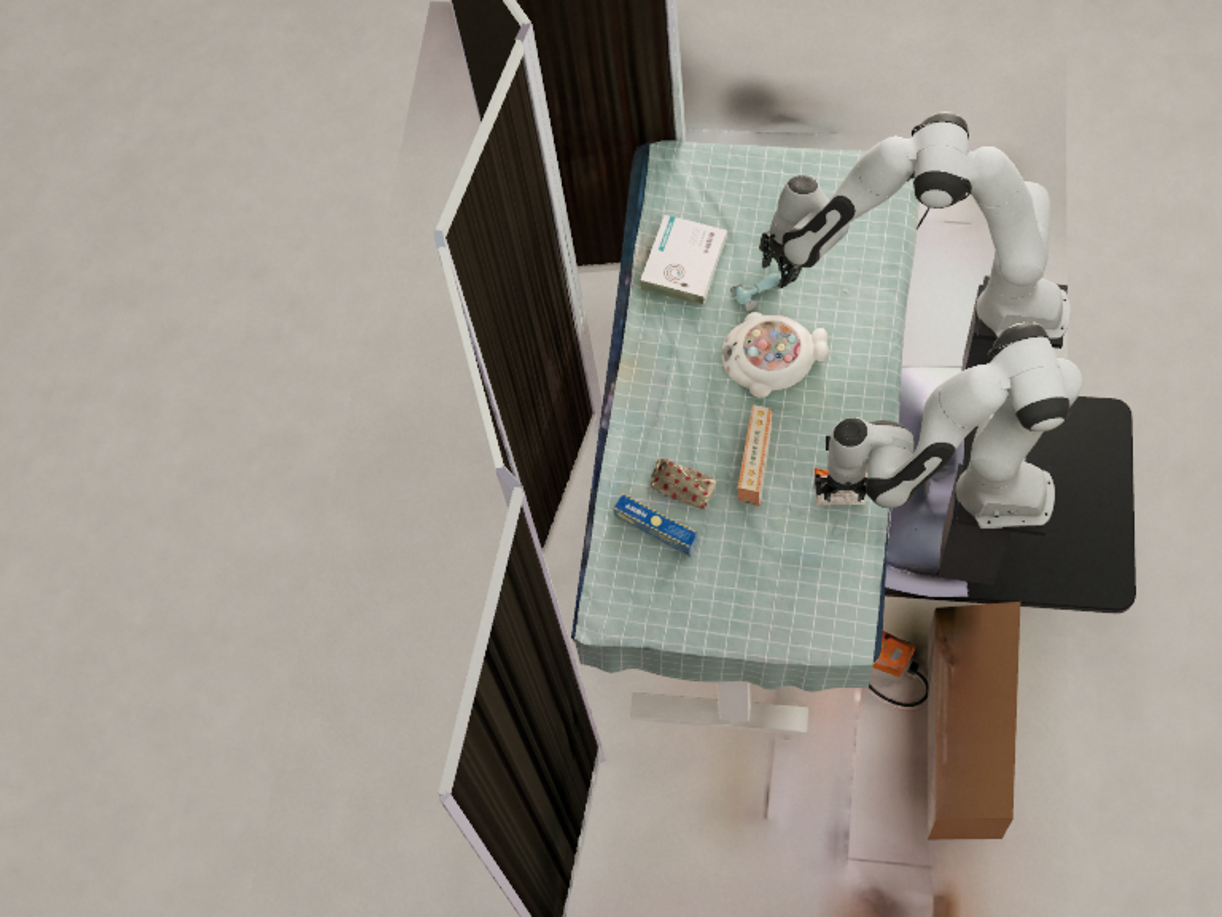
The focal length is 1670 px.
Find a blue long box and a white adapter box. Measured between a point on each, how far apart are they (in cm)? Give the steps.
Blue long box: pixel (648, 516), depth ~ 390.7 cm
White adapter box: pixel (692, 257), depth ~ 421.9 cm
Difference in the image plane ~ 65.4 cm
Depth difference = 421.9 - 390.7 = 31.2 cm
Straight-line distance = sqrt(difference in the image plane**2 + depth difference**2) = sqrt(65.4**2 + 31.2**2) = 72.5 cm
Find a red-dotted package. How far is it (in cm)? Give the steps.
Location: (688, 484)
Edges: (652, 472), (712, 496)
Size in the image = sqrt((712 - 652)**2 + (496 - 472)**2) = 65 px
Real size ~ 15.5 cm
Depth = focal length * real size / size in the image = 1670 * 15.5 / 65 = 398.2 cm
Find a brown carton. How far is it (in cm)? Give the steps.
Location: (982, 749)
Edges: (973, 604), (973, 838)
Size in the image = 838 - 604 = 234 px
Real size ~ 59.2 cm
Depth = focal length * real size / size in the image = 1670 * 59.2 / 234 = 422.5 cm
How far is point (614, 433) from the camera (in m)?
4.056
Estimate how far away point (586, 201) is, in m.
4.677
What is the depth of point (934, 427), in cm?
336.5
